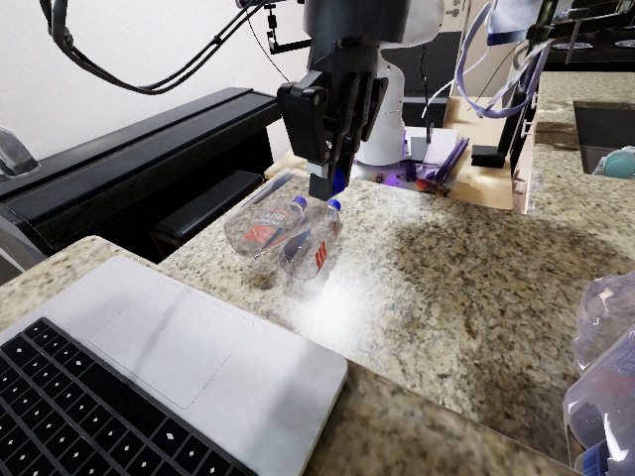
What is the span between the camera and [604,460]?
8.56 inches

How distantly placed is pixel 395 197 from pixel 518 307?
312 millimetres

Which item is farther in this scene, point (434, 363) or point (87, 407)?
point (434, 363)

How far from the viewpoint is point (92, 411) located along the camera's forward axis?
216 millimetres

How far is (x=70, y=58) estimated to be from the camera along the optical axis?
182 millimetres

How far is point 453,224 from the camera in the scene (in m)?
0.54

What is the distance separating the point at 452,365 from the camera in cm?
34.4

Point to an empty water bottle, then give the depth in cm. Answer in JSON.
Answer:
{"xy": [295, 213], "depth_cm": 29.0}

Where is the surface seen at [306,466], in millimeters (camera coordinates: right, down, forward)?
(-7, 144, 184)

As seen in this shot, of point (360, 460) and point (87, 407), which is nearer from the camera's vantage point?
point (360, 460)

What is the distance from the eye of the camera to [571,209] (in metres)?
0.54

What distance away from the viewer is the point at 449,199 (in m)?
0.60

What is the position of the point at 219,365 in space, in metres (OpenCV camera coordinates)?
(-0.078, 0.102, 0.232)

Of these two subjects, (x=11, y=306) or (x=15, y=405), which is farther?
(x=11, y=306)

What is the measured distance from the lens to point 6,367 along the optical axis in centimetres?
24.9

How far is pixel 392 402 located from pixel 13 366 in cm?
31.9

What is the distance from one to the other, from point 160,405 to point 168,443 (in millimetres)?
30

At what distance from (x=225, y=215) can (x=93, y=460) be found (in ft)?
1.62
